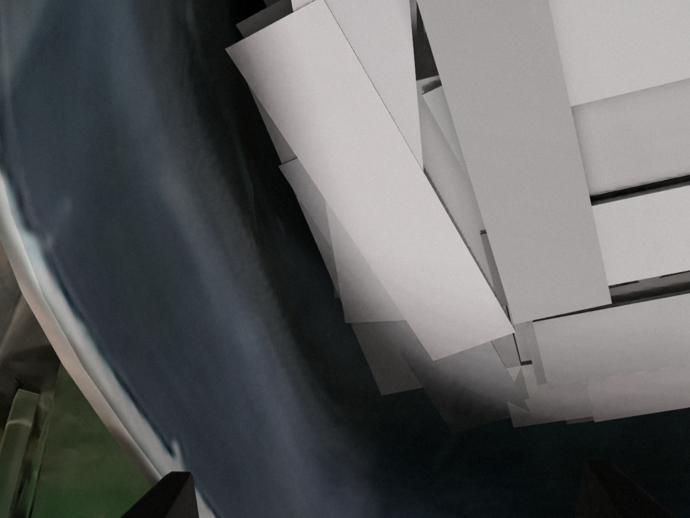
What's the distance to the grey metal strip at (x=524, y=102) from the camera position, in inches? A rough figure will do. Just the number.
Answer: 10
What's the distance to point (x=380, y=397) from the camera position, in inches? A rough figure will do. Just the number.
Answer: 16
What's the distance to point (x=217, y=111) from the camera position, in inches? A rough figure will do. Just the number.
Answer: 13
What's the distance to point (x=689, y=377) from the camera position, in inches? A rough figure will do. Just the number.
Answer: 13
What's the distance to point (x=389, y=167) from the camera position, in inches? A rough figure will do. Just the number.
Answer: 11
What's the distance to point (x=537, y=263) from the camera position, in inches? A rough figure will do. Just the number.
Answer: 12
